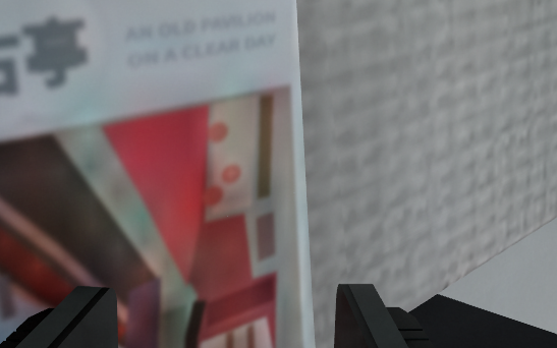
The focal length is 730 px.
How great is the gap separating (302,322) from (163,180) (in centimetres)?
6.2

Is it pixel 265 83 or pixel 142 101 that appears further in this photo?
pixel 265 83

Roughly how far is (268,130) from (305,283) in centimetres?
4.4

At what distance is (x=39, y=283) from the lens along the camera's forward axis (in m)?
0.139

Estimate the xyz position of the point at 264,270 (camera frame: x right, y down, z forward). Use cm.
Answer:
(-0.4, 2.4, 18.0)

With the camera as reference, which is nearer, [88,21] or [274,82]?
[88,21]

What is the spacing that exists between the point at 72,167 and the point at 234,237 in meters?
0.046

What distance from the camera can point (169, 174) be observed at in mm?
156

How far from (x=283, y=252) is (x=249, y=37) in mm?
55

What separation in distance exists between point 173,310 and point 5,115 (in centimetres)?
5.9

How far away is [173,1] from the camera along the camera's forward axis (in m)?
0.149

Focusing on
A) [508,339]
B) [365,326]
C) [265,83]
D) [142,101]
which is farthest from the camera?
[508,339]

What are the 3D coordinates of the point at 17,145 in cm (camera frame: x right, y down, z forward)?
(-4.8, -0.5, 13.2)

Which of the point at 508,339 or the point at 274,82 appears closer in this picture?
the point at 274,82

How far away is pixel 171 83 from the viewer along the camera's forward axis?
152mm

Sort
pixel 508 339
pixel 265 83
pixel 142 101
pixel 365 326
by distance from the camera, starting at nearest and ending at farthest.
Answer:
1. pixel 365 326
2. pixel 142 101
3. pixel 265 83
4. pixel 508 339

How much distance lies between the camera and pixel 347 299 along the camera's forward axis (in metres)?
0.139

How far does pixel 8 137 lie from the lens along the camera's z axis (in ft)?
0.427

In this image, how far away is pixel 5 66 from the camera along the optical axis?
0.128 metres

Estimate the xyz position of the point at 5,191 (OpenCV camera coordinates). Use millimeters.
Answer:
(-50, 3, 131)

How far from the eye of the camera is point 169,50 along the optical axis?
0.494 feet

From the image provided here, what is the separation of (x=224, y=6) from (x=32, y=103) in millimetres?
49

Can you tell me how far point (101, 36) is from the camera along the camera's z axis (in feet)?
0.458
